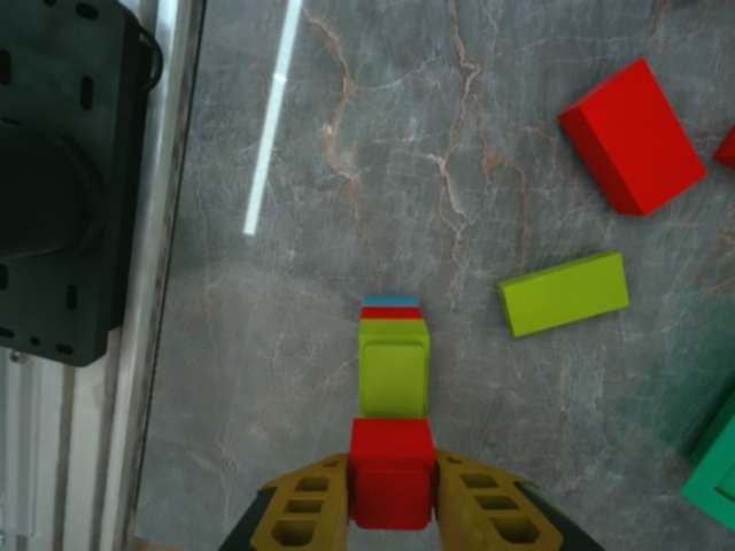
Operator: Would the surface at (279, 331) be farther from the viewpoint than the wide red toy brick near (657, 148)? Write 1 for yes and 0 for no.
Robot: 1
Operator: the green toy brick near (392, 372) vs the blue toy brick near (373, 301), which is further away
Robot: The blue toy brick
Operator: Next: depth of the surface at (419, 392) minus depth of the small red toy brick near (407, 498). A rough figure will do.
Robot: 3 centimetres
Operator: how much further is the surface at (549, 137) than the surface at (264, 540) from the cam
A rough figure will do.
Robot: 10 centimetres
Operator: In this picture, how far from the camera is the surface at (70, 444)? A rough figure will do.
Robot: 23 centimetres
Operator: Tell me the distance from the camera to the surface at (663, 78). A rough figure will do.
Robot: 16 centimetres
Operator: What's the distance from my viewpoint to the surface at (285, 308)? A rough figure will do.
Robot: 20 centimetres
